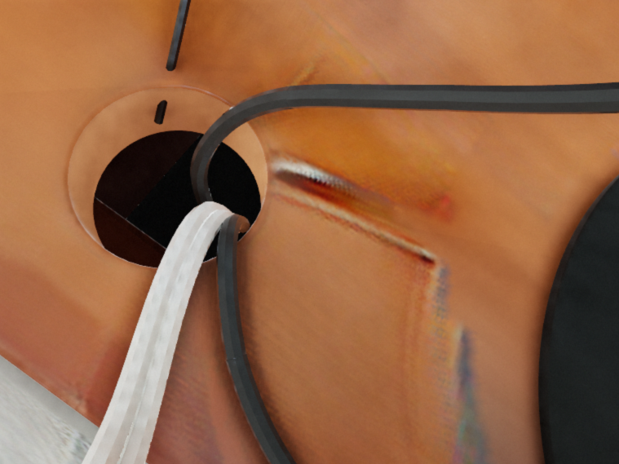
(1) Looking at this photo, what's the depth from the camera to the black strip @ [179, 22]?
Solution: 14.1 centimetres.
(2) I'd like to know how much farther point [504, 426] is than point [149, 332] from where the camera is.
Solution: 3.3 centimetres.
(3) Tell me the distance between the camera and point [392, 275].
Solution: 14.4 centimetres.
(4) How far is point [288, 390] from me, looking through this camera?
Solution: 13.1 centimetres.
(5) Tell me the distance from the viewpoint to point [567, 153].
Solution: 16.4 centimetres.
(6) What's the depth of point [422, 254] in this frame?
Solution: 14.7 centimetres.
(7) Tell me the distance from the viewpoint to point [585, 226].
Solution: 15.2 centimetres.
